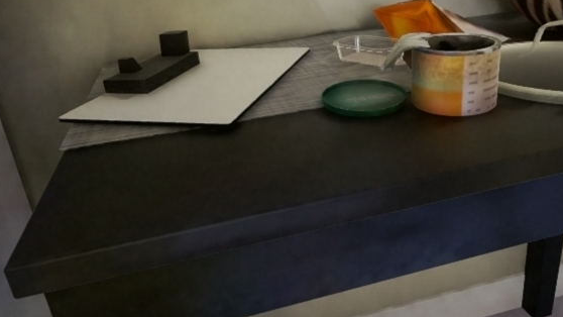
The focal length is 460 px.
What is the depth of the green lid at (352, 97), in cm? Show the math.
True span ≈ 8.7 cm
Opposite edges: (321, 97), (406, 97)
Span in pixels = 406 - 321 = 85 px
Distance = focal length × true span / span in pixels = 460 × 8.7 / 85 = 47.1 cm
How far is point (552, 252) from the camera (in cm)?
104.8
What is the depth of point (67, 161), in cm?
40.7
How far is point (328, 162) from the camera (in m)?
0.364
